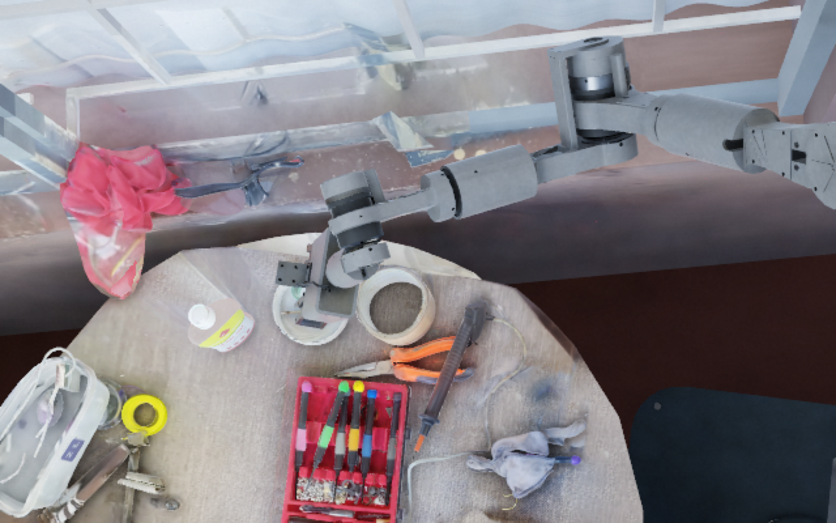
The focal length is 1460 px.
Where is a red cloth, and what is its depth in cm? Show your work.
Position in the image: (127, 194)
Edge pixels: (81, 255), (151, 149)
Apparent size = sqrt((151 - 81)**2 + (255 - 149)**2) = 127 px
Actual size ~ 15.9 cm
Depth = focal length * actual size / apparent size = 1460 * 15.9 / 127 = 182.8 cm
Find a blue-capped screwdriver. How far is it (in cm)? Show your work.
Position in the image: (371, 408)
Edge pixels: (362, 500), (372, 389)
Apparent size = sqrt((372 - 362)**2 + (500 - 389)**2) = 111 px
Actual size ~ 13.3 cm
Depth = focal length * actual size / apparent size = 1460 * 13.3 / 111 = 174.9 cm
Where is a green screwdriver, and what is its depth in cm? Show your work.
Position in the image: (321, 439)
Edge pixels: (304, 492), (346, 382)
Apparent size = sqrt((346 - 304)**2 + (492 - 382)**2) = 118 px
Actual size ~ 14.1 cm
Depth = focal length * actual size / apparent size = 1460 * 14.1 / 118 = 174.5 cm
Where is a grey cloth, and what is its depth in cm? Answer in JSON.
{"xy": [525, 472], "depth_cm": 171.8}
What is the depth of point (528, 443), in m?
1.71
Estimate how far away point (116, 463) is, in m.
1.79
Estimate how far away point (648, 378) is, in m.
2.48
